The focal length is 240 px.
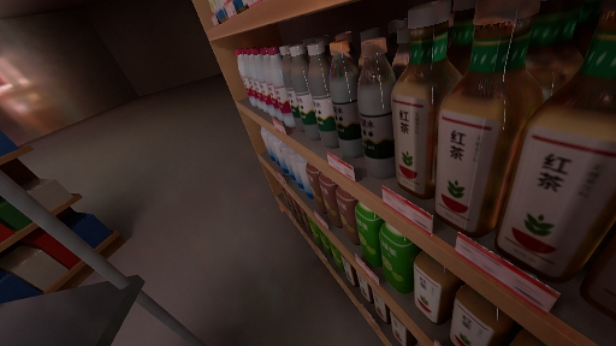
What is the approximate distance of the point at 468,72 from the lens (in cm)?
22.2

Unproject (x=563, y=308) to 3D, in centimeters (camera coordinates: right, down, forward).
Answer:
(23.7, 12.5, 22.2)

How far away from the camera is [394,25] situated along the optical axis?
1.426ft

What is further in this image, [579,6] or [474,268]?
[474,268]

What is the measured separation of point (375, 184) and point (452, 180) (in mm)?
158

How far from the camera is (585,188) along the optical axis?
17.6cm

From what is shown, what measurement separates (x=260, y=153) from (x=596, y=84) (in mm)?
1294

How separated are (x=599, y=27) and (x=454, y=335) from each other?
497mm

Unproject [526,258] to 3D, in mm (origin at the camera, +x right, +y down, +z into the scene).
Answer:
(223, 87, 244)

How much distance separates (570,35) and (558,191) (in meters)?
0.150

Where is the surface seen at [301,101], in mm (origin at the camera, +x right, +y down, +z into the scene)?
(-15, -171, 560)

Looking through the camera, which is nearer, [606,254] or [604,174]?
[604,174]

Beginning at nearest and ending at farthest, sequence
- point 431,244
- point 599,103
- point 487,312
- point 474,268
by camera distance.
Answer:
1. point 599,103
2. point 474,268
3. point 431,244
4. point 487,312

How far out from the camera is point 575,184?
0.180 meters

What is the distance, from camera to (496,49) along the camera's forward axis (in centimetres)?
19.5

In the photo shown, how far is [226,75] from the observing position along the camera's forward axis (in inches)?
44.04

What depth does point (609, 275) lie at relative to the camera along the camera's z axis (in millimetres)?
192

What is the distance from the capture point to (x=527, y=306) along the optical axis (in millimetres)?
229

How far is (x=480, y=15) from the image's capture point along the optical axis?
0.631 ft

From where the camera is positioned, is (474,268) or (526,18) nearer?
(526,18)

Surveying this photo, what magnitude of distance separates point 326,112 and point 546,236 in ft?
1.271

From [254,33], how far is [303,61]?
75.4 centimetres

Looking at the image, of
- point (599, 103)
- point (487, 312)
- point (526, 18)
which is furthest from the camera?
point (487, 312)
